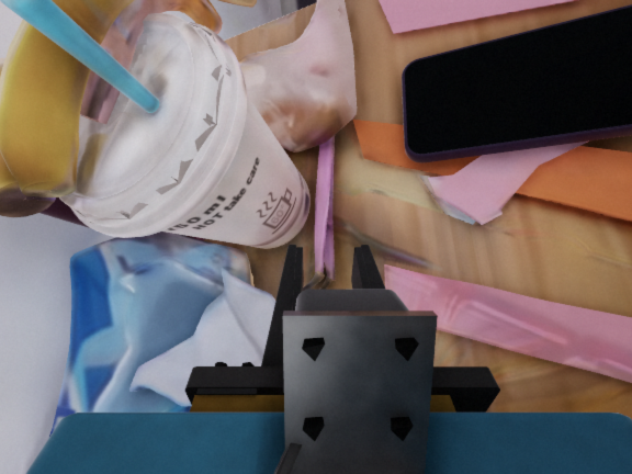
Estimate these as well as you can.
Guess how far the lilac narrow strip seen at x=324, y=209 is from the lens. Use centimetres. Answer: roughly 18.1 centimetres
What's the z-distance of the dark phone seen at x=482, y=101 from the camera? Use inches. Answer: roughly 6.6 inches
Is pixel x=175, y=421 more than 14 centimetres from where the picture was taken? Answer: no
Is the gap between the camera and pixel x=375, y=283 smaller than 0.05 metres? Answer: no
